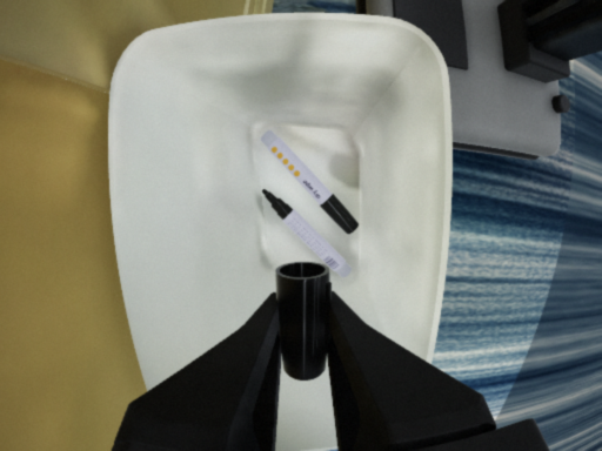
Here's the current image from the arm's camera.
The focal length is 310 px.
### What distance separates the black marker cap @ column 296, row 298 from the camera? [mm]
95 millimeters

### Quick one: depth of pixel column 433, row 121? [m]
0.127 meters

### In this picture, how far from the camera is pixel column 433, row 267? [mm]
136 millimeters

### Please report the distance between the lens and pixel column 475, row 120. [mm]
498 millimeters

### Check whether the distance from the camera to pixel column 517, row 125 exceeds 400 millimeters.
yep

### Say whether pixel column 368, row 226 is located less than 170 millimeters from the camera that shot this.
nope

